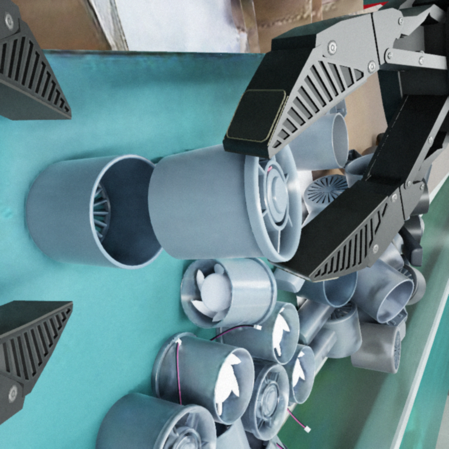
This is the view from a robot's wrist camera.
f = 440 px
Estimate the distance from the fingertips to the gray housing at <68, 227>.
About 1.4 cm from the gray housing at <68, 227>.

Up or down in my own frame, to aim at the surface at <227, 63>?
Shift up.

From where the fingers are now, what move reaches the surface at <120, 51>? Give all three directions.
Looks like 0.4 cm right, 10.8 cm up and 9.1 cm forward.

